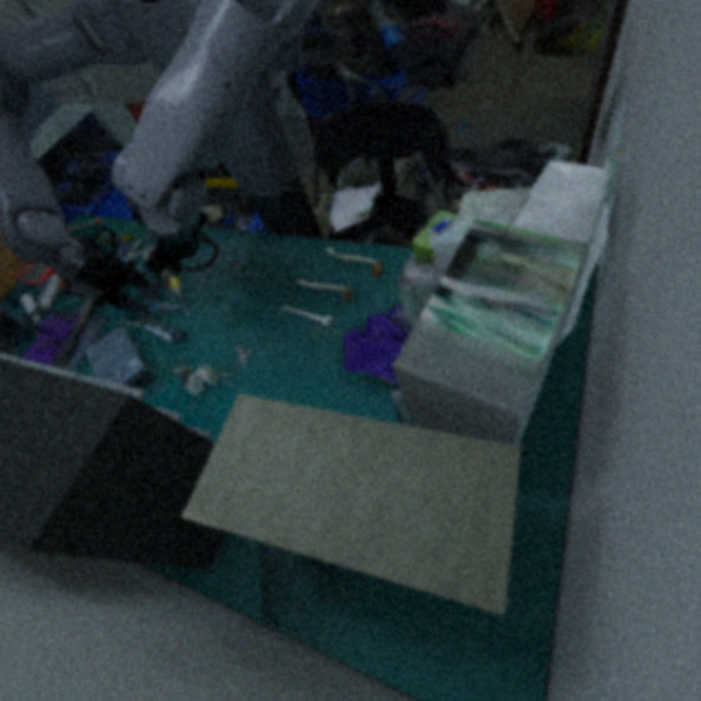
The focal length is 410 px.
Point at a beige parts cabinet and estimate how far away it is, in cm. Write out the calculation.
Pixel: (412, 479)
Opposite edges: (216, 441), (513, 531)
Span in the image = √((513 - 216)² + (531 - 441)²) = 310 px
True span ≈ 32.0 cm
Distance = focal length · true span / span in the image = 410 · 32.0 / 310 = 42.3 cm
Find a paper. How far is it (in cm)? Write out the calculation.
Pixel: (352, 203)
Opposite edges: (329, 213), (375, 197)
Span in the image = √((375 - 329)² + (213 - 197)²) = 49 px
True span ≈ 18.6 cm
Distance = focal length · true span / span in the image = 410 · 18.6 / 49 = 155.6 cm
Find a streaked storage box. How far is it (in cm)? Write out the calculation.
Pixel: (504, 310)
Opposite edges: (424, 309), (553, 352)
Span in the image = √((553 - 424)² + (352 - 309)²) = 136 px
True span ≈ 15.2 cm
Distance = focal length · true span / span in the image = 410 · 15.2 / 136 = 45.8 cm
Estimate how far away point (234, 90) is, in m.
0.48
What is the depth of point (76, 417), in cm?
47.3
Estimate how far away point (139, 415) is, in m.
0.49
